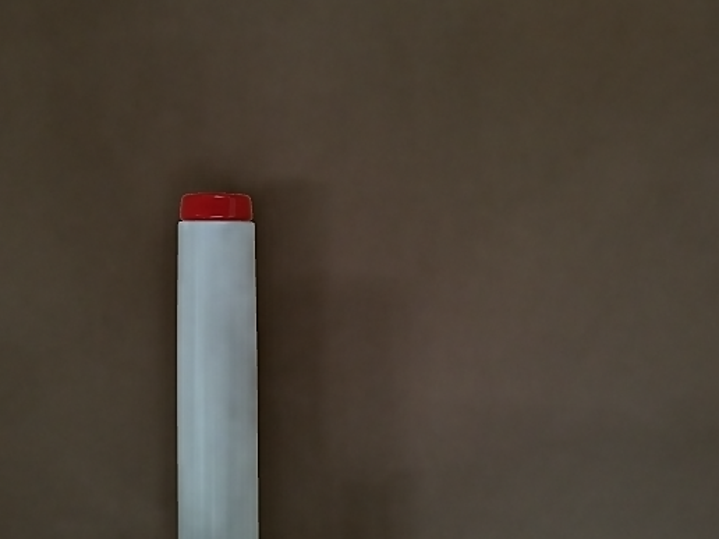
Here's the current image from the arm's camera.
Prompt: Looking at this photo, what's the depth of pixel 467,84? Reply in plain English.
Response: In this image, the depth of pixel 467,84 is roughly 6.1in.

Prompt: Camera distance of pixel 662,432? Reply in plain English.
Response: The camera sees pixel 662,432 at a depth of 6.4in.

Prompt: Quick sanity check: pixel 94,142 more than 9.6in out from the camera? Return a boolean.
Response: False

Prompt: camera to pixel 634,134 distance pls
Reply in plain English.
Response: In camera coordinates, pixel 634,134 has a depth of 6.2in.

